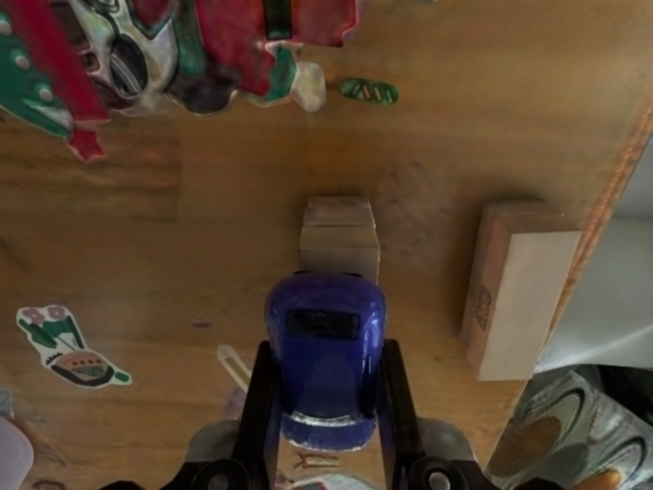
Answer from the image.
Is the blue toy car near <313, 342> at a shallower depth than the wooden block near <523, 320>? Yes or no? yes
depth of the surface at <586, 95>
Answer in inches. approx. 5.0 inches
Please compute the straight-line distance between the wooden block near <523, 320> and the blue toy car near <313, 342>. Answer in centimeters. approx. 9.6 centimeters
